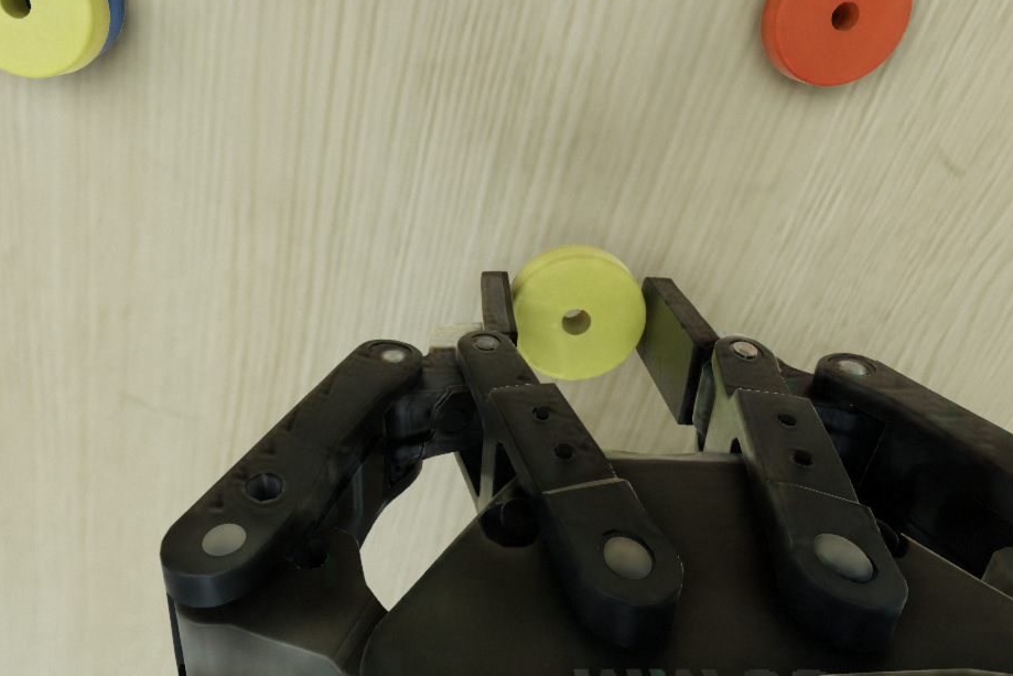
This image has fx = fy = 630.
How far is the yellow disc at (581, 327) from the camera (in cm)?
17.3
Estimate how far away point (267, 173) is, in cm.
19.5
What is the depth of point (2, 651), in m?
0.277
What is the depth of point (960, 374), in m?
0.223
